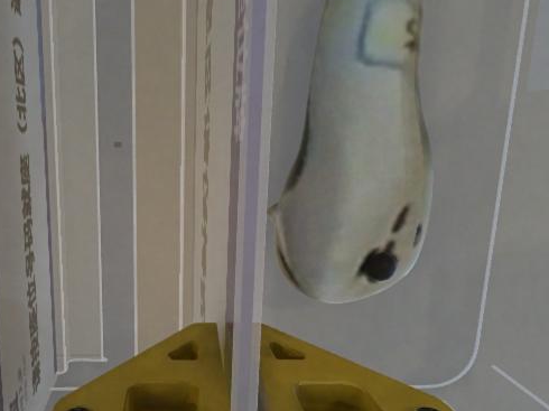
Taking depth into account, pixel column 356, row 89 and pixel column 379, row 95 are 0.8 centimetres apart.
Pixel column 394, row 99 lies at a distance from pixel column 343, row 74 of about 2.1 centimetres.
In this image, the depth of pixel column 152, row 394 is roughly 7.4 centimetres.
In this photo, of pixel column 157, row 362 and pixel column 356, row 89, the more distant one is pixel column 356, row 89.
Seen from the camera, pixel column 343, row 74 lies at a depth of 20.5 centimetres.
